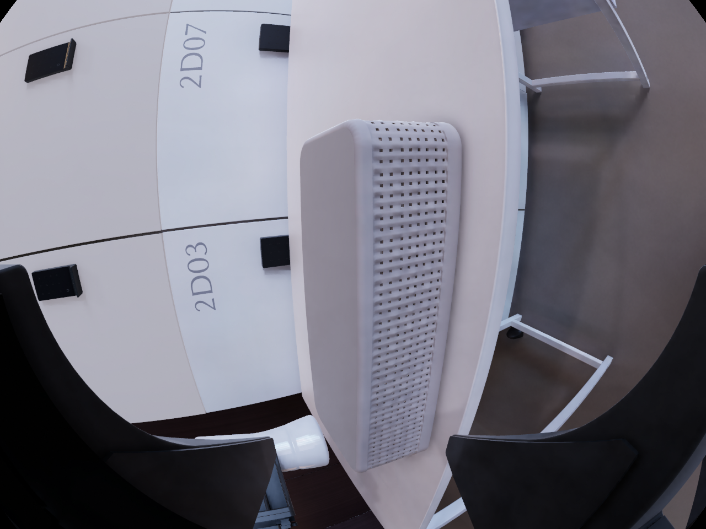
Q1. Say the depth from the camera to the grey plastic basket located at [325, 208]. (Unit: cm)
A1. It's roughly 16.1 centimetres from the lens.

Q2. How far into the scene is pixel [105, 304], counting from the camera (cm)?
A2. The camera is 37.5 centimetres from pixel [105, 304].

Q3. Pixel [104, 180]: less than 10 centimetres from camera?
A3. No.

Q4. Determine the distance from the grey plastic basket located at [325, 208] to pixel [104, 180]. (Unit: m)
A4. The distance is about 0.423 metres.

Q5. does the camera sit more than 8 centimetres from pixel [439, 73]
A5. Yes.

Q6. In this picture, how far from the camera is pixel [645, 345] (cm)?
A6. It's roughly 48.9 centimetres from the lens.

